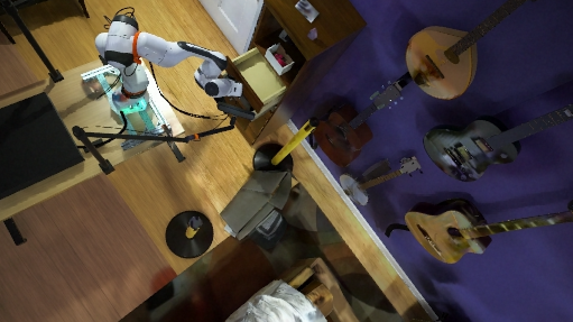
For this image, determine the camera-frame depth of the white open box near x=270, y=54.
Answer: 2.00 meters
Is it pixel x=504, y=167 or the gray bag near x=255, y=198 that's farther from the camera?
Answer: the gray bag near x=255, y=198
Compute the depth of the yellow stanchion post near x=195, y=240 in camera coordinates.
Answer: 2.71 meters
